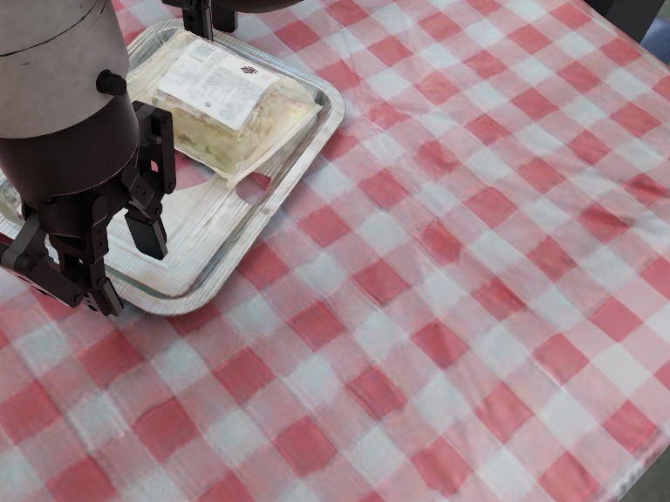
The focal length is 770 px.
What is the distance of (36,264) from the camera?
40.3 cm

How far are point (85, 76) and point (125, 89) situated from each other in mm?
19

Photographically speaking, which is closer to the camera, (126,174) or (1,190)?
(126,174)

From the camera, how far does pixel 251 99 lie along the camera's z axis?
0.566m

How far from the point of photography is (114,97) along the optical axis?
37.7cm

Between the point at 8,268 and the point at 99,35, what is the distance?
0.140 m

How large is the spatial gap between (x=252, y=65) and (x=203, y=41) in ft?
0.142

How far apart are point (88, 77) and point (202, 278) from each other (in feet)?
0.705

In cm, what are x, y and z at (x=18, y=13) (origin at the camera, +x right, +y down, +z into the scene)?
(-12.7, -9.5, 30.8)

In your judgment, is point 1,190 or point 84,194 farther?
point 1,190

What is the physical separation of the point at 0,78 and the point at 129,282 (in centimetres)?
21.7

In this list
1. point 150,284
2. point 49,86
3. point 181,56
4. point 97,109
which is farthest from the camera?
point 181,56

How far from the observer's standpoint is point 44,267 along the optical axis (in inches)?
16.19

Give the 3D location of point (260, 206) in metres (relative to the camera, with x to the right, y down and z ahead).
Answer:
(-0.055, -0.033, 0.570)

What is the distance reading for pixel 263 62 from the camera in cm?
64.7

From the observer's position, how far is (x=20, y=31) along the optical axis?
31.2 centimetres

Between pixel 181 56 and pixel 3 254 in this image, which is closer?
pixel 3 254

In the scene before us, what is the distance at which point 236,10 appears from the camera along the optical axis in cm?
30.7

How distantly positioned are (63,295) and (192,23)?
282mm

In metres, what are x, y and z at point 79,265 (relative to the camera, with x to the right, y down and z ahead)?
(-0.153, 0.009, 0.463)

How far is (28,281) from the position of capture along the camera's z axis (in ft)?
1.386

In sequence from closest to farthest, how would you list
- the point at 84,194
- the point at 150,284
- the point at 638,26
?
the point at 84,194
the point at 150,284
the point at 638,26

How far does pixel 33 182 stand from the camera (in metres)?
0.386
